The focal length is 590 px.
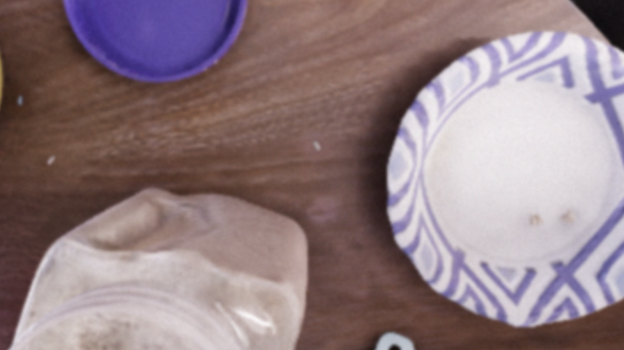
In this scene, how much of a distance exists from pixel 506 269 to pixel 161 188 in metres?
0.199

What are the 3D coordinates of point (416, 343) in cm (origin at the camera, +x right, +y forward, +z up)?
(6.1, 34.2, -9.9)

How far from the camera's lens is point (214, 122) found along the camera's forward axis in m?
0.325

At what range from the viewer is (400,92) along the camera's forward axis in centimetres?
32.0

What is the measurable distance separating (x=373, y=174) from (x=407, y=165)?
39mm

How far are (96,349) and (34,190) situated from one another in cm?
14.5

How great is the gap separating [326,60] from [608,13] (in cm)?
126.1

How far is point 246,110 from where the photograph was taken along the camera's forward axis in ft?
1.061

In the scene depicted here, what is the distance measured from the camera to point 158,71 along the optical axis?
12.58 inches

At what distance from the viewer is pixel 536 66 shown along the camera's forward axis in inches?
11.60

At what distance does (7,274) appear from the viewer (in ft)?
1.115

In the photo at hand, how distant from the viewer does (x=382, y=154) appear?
12.82 inches

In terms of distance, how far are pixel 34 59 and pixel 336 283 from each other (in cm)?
21.0

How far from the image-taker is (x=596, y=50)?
0.914ft

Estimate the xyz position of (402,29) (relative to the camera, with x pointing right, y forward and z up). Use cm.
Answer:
(4.8, 31.5, 7.8)

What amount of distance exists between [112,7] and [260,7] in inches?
3.12

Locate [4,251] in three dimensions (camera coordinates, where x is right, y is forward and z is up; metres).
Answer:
(-0.178, 0.338, -0.045)

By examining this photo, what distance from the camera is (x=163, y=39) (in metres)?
0.316
